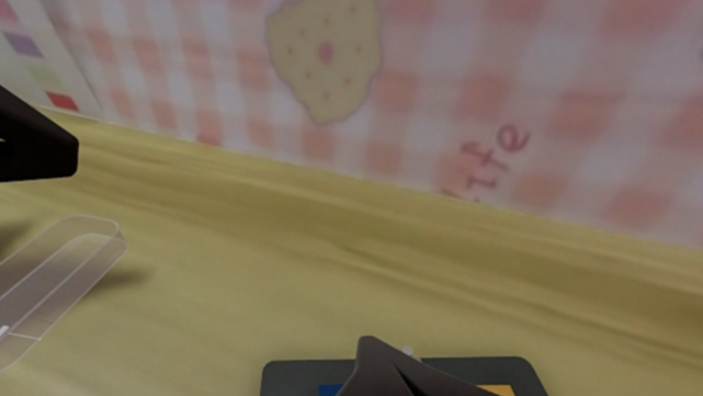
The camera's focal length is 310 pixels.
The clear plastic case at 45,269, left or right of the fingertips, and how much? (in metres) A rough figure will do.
Left by 0.15 metres.
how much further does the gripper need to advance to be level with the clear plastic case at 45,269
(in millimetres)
63 millimetres.
